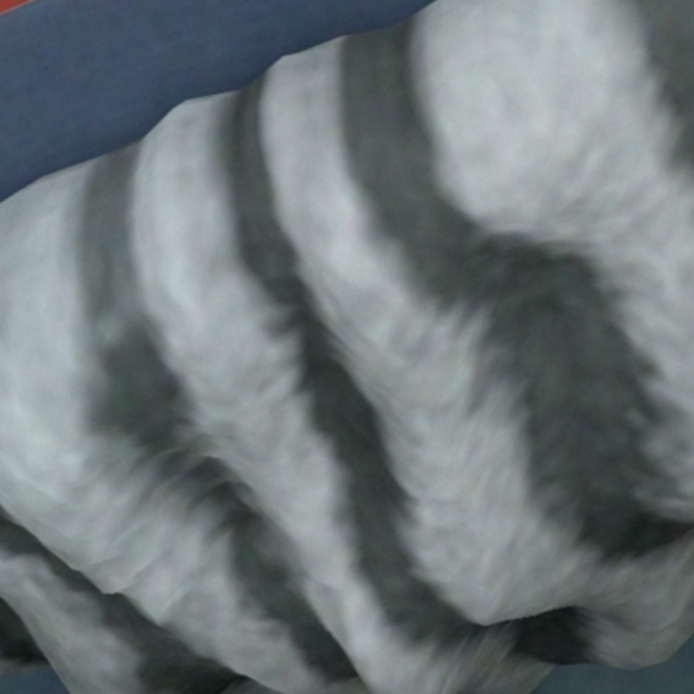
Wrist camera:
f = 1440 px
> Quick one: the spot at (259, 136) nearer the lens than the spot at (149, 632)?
Yes.
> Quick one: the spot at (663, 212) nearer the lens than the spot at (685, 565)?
Yes.
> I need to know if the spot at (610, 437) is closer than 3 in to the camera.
No.
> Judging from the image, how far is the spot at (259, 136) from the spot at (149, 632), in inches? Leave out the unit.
1.9
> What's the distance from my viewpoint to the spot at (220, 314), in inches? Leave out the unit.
3.8
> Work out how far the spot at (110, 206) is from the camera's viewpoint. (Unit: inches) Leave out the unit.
4.0
